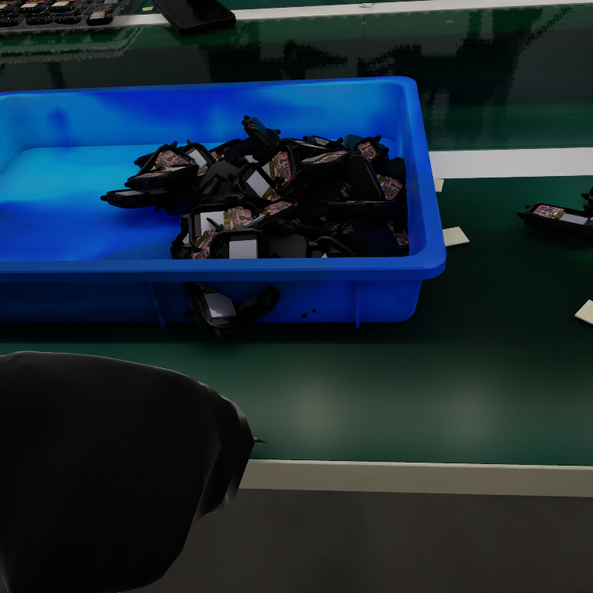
- lens-to-surface at (335, 462) distance: 30 cm
- farther from camera (the surface at (89, 254) vs the surface at (25, 533)): The surface at (89, 254)
- nearer the camera, the surface at (366, 117) or the black watch units at (148, 182): The black watch units at (148, 182)
- dist the surface at (89, 254) to the black watch units at (148, 182): 7 cm
